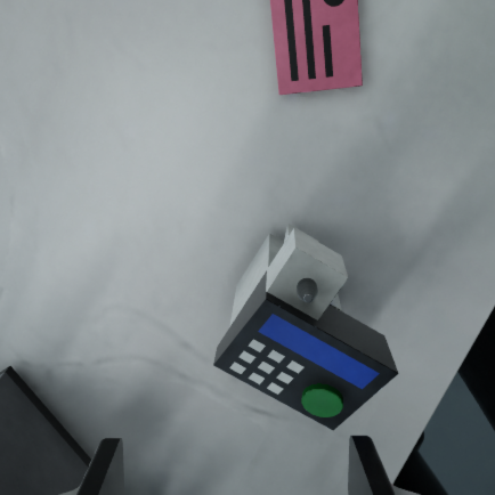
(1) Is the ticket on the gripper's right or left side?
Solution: right
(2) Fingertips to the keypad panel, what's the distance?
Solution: 4.5 centimetres
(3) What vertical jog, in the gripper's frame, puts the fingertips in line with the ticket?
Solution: up by 14.0 centimetres
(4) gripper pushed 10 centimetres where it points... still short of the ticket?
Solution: no
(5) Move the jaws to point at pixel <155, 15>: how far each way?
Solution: left by 3.3 centimetres / up by 14.8 centimetres
